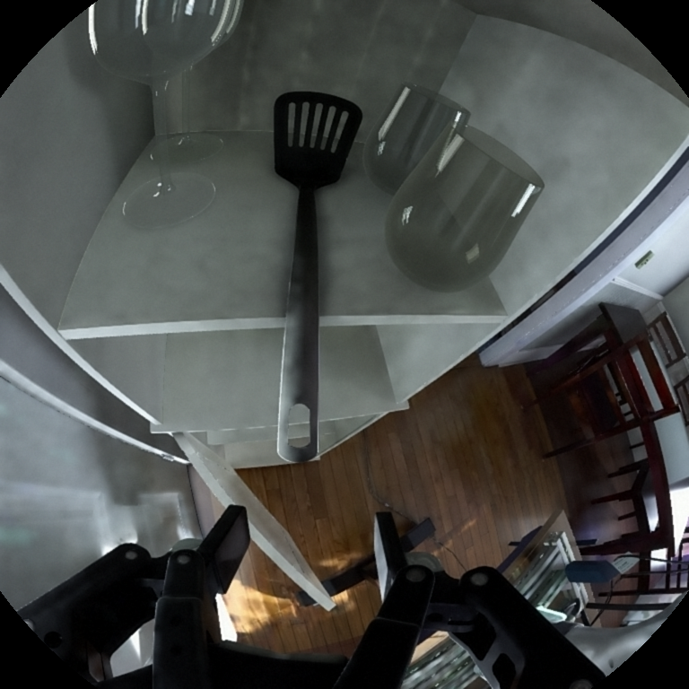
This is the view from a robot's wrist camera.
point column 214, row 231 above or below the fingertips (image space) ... above
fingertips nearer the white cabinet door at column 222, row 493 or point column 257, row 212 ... point column 257, row 212
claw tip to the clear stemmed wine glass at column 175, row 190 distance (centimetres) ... 25.1
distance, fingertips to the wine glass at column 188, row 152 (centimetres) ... 33.2
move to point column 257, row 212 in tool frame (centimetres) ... left by 5.4 / up by 18.3 / forward by 9.6
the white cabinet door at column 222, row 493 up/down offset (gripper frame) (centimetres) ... down by 11.9
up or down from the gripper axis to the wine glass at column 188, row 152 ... up
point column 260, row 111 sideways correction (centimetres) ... left by 8.5
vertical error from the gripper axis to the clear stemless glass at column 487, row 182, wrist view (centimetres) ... up by 16.4
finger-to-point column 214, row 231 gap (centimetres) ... 19.5
